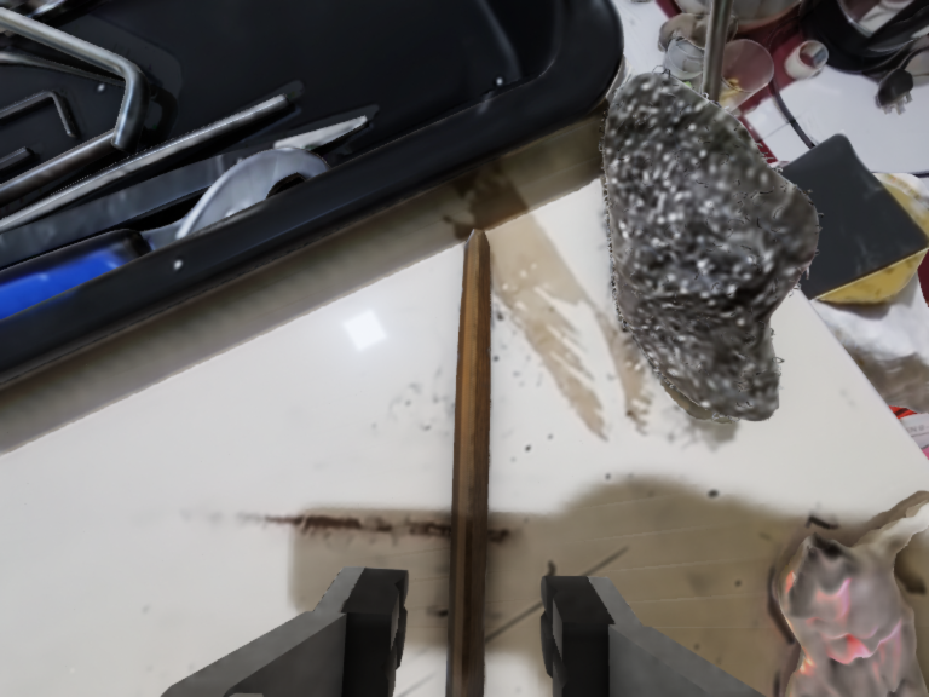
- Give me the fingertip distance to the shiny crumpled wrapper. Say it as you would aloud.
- One hundred thirty-six millimetres
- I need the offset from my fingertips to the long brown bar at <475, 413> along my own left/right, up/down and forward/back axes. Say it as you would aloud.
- Right by one millimetre / up by thirty-nine millimetres / forward by thirty-nine millimetres
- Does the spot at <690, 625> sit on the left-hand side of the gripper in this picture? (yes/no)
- No
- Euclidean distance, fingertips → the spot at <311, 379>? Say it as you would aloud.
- Ninety-eight millimetres
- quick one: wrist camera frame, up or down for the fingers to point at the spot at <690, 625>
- Down
